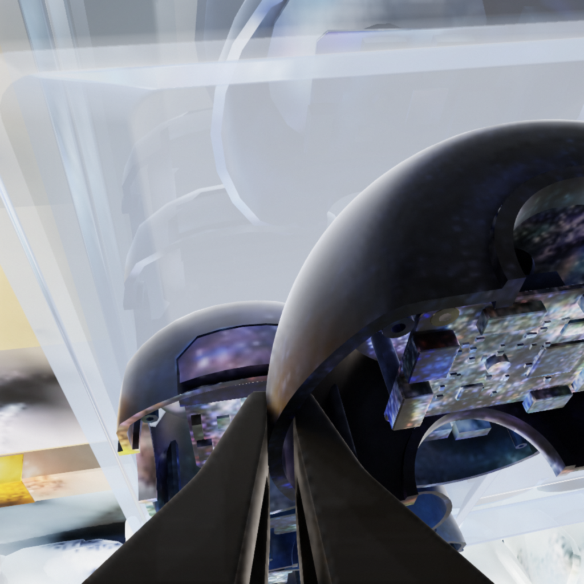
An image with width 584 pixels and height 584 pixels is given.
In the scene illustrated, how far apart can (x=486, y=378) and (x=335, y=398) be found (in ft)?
0.118

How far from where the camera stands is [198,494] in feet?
0.237

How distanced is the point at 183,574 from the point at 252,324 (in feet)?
0.390

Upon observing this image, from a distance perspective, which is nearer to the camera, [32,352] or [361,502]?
[361,502]

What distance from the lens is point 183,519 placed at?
2.62 inches

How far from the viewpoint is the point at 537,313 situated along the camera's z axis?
10.3cm

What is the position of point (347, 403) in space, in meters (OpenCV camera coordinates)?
(0.014, 0.027, 0.148)

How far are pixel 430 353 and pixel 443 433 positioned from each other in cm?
13.6

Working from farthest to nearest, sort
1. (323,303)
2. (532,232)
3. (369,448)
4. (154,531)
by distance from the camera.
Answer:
(369,448) → (532,232) → (323,303) → (154,531)

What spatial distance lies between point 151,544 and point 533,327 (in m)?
0.075

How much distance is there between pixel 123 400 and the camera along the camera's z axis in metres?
0.170

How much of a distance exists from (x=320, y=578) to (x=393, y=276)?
3.8 centimetres

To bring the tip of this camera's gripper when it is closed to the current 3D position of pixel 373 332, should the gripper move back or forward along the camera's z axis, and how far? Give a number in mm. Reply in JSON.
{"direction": "back", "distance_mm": 33}

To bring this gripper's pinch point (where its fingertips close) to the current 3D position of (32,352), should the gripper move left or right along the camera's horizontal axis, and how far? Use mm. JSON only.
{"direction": "left", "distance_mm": 147}

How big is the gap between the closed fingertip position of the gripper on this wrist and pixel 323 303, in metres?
0.034

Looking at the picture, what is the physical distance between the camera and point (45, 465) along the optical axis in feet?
1.419

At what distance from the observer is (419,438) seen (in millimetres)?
144

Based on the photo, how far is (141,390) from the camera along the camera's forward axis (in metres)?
0.166

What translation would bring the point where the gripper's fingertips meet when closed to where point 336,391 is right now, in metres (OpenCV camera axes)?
(0.013, 0.000, 0.029)

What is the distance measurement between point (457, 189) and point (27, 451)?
42.6 centimetres

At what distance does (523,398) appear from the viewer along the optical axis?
0.134m

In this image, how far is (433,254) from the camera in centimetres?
8.4

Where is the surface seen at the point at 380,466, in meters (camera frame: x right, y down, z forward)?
(0.020, 0.040, 0.142)

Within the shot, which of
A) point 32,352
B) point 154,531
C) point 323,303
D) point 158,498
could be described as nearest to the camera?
point 154,531

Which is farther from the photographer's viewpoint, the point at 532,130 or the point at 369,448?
the point at 369,448

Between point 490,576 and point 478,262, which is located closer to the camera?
point 478,262

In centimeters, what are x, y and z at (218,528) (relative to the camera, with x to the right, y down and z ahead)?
(-0.8, 2.5, 6.5)
